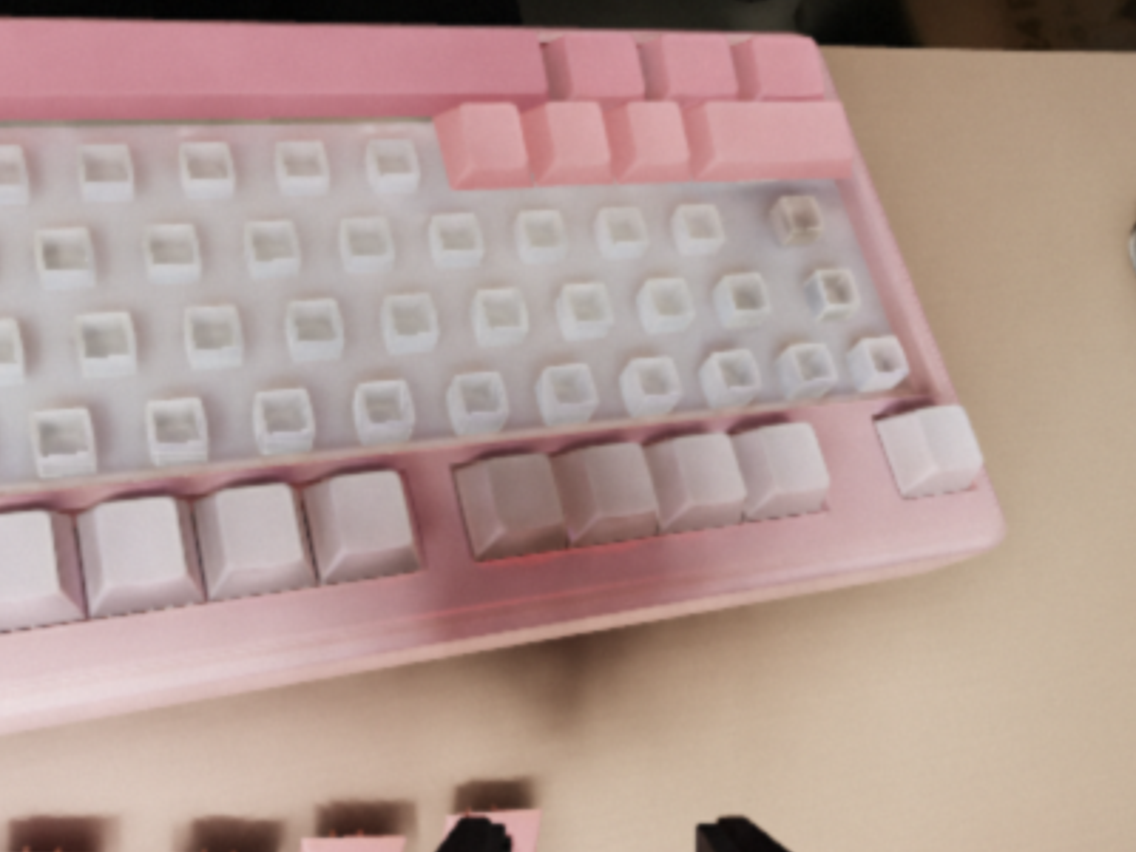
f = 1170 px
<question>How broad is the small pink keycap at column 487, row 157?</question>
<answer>approx. 1.7 centimetres</answer>
